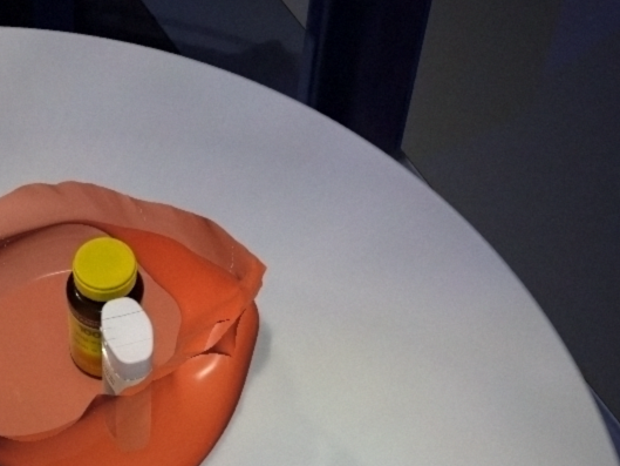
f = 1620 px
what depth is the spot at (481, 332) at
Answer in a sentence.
The depth is 1.143 m.
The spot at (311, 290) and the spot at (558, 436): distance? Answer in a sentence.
They're about 0.201 m apart.
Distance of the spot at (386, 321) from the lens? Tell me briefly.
Roughly 1.141 m from the viewpoint.
